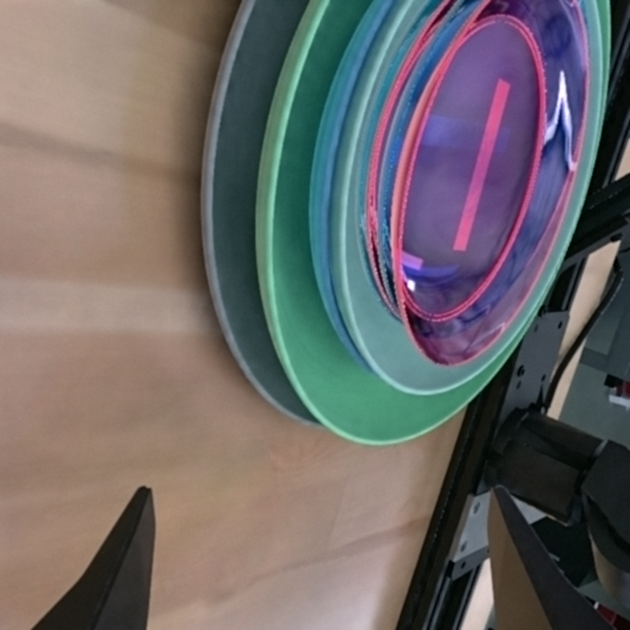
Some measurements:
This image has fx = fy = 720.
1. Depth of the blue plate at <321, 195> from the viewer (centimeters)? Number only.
24.5
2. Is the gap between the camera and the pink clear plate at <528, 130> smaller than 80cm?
yes
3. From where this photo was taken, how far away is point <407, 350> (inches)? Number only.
13.1
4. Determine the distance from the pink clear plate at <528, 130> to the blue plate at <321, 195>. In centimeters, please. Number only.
13.0
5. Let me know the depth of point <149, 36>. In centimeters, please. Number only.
22.7
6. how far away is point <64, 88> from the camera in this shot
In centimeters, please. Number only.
21.2
